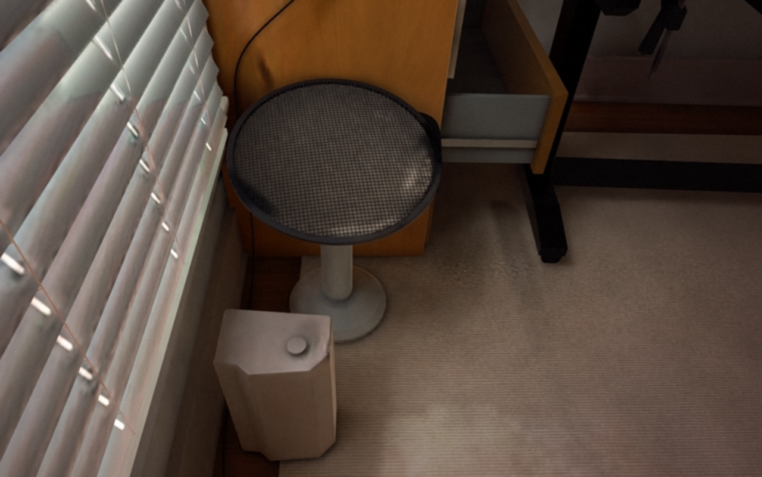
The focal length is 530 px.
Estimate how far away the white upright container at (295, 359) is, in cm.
83.4
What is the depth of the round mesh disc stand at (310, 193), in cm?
90.0
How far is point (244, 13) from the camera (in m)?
0.93
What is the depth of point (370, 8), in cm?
93.3
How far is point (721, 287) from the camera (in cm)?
135.1
